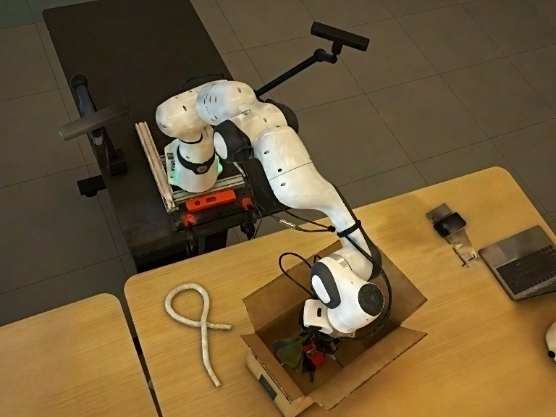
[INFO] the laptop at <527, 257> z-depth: 7 feet
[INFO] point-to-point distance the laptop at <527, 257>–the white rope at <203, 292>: 4 feet
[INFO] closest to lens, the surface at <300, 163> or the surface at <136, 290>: the surface at <300, 163>
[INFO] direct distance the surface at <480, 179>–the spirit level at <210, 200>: 3 feet
